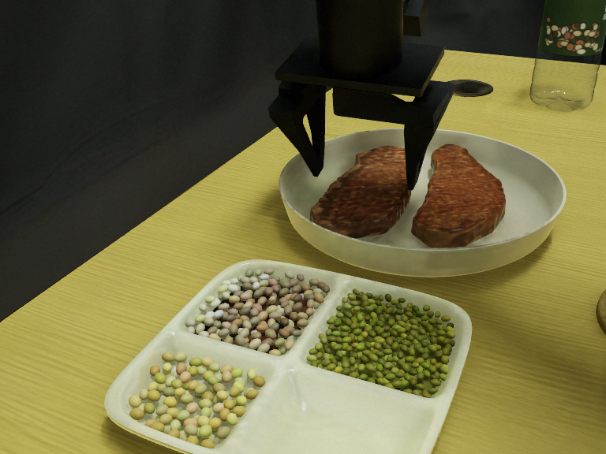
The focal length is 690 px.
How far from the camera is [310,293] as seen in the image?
0.427m

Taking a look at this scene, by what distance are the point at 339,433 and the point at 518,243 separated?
0.605 feet

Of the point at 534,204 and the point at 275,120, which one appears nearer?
the point at 275,120

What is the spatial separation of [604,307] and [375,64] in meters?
0.210

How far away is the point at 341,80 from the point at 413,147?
0.225 feet

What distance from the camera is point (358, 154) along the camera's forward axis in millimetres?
592

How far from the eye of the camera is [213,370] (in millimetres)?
372

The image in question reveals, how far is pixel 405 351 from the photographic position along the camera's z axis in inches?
14.86

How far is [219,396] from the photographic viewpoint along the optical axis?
35.4 cm

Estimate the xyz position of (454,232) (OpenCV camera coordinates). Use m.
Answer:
(0.106, 0.004, 0.483)

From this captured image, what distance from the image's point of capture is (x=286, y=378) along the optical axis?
359 mm

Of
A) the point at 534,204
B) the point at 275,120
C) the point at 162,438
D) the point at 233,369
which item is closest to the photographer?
the point at 162,438

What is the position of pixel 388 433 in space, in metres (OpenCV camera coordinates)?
(0.042, 0.102, 0.339)

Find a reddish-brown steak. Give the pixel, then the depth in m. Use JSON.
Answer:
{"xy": [465, 198], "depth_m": 0.523}

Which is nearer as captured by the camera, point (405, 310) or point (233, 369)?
point (233, 369)

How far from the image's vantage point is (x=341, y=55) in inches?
17.69

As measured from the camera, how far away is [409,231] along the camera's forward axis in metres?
0.512

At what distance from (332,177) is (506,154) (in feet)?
0.481
